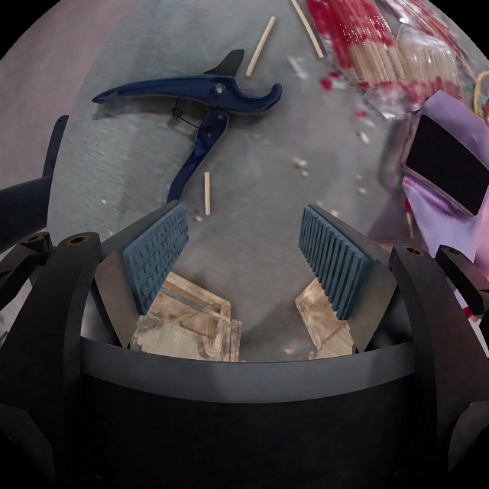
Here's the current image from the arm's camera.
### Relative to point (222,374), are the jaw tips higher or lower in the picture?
higher

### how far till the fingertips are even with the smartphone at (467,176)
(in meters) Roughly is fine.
0.07 m

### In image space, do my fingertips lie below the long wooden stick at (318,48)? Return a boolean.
true

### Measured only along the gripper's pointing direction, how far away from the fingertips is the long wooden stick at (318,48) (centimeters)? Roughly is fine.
10 cm

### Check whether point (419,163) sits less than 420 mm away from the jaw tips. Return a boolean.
true

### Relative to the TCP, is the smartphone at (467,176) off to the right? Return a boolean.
true

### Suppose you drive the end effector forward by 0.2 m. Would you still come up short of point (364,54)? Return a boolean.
false

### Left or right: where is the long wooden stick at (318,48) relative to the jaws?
right

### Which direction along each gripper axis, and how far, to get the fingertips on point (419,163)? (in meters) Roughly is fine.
0.21 m right, then 0.05 m up, then 0.09 m forward

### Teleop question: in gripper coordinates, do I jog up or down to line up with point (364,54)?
up

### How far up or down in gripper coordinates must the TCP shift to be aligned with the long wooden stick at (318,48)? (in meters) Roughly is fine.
0.16 m up

